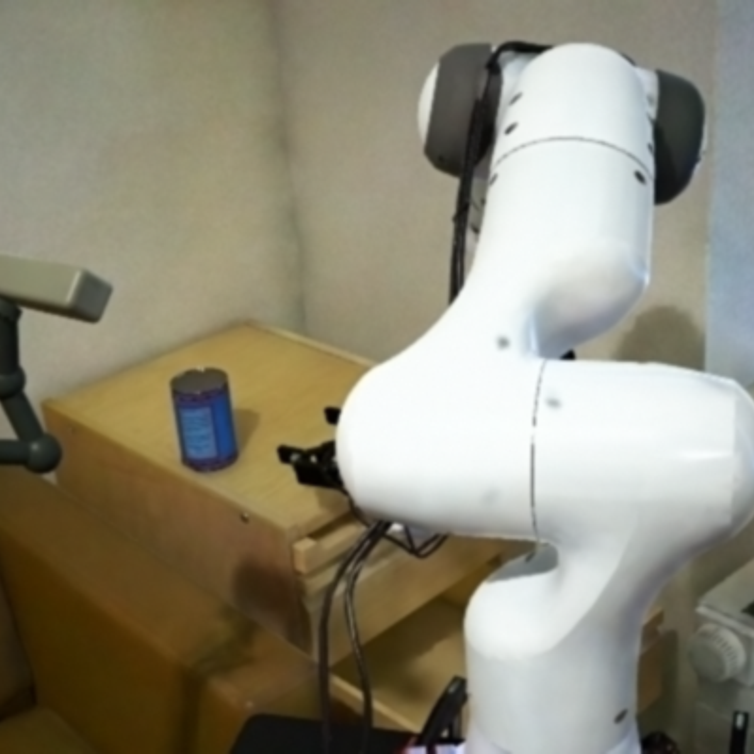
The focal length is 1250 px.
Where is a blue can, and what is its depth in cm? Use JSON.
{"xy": [200, 421], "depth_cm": 158.0}
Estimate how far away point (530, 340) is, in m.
0.76
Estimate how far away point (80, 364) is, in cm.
187.0
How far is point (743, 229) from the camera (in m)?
1.49
